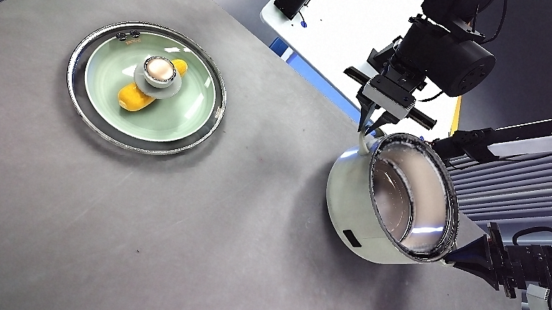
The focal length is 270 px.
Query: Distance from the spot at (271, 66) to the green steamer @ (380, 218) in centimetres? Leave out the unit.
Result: 39.1
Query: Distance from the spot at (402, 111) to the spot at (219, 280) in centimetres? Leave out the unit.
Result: 37.2
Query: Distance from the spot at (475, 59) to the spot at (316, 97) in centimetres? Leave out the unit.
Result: 36.8
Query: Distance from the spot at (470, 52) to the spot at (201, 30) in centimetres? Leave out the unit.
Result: 46.1
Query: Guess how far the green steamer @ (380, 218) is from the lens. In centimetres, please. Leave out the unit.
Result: 43.5
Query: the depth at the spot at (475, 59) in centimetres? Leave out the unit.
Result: 31.0
